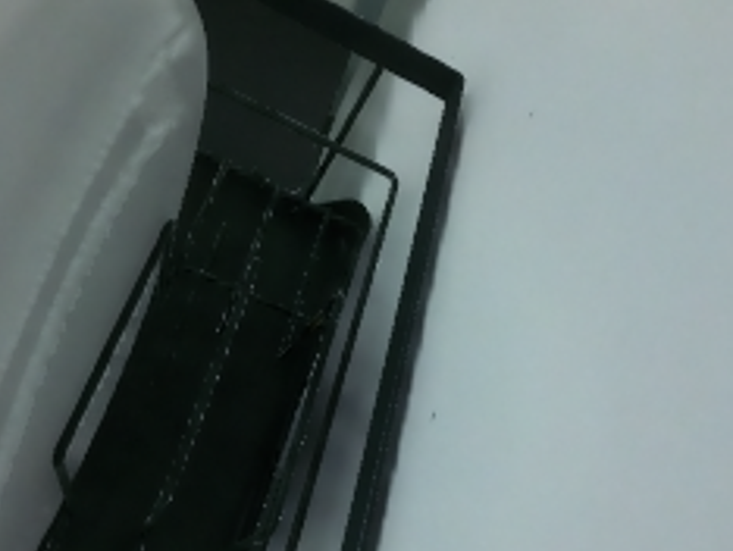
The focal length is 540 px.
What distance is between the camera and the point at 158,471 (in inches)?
8.15

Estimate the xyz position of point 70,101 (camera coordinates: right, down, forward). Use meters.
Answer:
(-0.039, -0.021, 0.072)

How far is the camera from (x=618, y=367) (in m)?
0.081

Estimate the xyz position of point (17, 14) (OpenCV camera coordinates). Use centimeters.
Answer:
(-4.4, -3.1, 7.0)

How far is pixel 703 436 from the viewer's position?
63 millimetres

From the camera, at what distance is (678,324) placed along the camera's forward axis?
0.076 meters

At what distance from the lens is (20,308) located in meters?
0.065

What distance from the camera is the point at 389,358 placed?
157 millimetres

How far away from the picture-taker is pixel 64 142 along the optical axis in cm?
7.1

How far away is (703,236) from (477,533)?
0.057m

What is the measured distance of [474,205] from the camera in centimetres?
17.1

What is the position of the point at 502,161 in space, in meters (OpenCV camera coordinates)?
(0.036, -0.028, 0.166)

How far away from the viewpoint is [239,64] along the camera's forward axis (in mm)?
368

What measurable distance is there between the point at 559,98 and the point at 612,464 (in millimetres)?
101

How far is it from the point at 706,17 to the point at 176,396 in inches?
8.22
